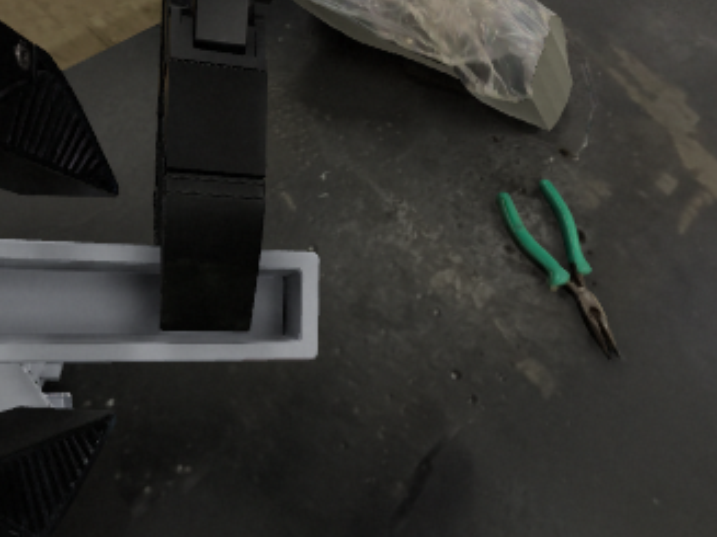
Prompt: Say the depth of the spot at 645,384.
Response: 564 millimetres from the camera.

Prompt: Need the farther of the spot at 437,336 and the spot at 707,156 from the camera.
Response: It's the spot at 707,156.

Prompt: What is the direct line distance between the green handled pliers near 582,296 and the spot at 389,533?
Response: Looks like 258 millimetres.

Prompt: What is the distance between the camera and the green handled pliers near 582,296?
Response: I'd estimate 574 millimetres.

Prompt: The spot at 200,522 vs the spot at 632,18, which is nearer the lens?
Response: The spot at 200,522 is nearer the lens.

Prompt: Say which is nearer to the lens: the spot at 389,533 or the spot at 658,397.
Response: Pretty sure it's the spot at 389,533.

